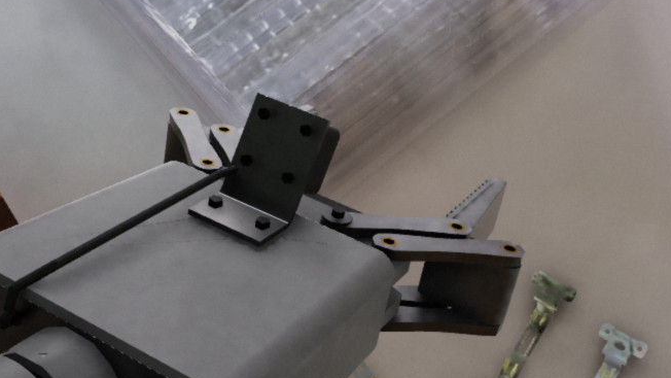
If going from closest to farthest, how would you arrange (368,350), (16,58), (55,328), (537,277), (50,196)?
(55,328)
(368,350)
(537,277)
(50,196)
(16,58)

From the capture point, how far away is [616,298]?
2.093 ft

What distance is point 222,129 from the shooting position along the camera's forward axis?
370 millimetres

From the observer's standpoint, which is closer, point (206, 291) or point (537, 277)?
point (206, 291)

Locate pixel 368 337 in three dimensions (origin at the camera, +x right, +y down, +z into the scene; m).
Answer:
(0.011, 0.047, 0.299)

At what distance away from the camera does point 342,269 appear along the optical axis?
28.3cm

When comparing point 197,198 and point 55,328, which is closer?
point 55,328

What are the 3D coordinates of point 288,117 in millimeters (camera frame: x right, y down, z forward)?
(-15, -23, 298)

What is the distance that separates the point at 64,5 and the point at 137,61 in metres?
0.107

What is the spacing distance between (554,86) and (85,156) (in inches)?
15.11

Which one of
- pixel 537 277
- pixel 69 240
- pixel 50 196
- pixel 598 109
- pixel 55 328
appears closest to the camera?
pixel 55 328

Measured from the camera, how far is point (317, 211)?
33.2 cm

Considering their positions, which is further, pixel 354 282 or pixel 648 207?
pixel 648 207

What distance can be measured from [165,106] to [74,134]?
8.1cm

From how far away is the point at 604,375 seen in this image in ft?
2.017

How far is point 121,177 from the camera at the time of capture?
76.2 cm

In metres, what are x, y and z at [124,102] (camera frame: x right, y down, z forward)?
(-0.180, -0.074, 0.796)

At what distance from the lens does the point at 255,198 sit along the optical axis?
0.986ft

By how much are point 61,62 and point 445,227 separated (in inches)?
23.17

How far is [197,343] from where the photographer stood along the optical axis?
0.237 m

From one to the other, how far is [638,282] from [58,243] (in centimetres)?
47.2

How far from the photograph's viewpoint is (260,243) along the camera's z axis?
11.14 inches

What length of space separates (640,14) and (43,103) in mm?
502
